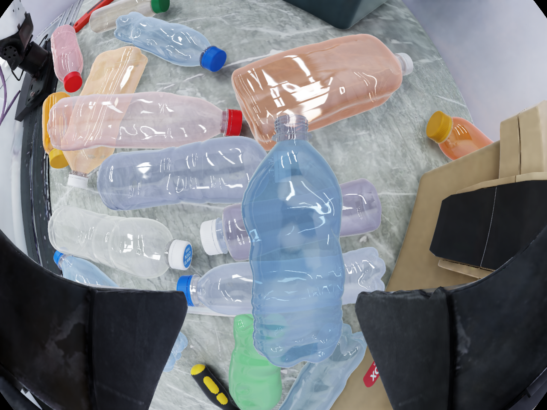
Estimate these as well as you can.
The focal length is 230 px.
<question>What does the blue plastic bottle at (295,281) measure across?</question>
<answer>69 millimetres.</answer>
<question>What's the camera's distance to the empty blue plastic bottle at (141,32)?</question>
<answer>212 millimetres.</answer>
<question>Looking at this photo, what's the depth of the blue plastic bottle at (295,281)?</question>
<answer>162 millimetres.</answer>
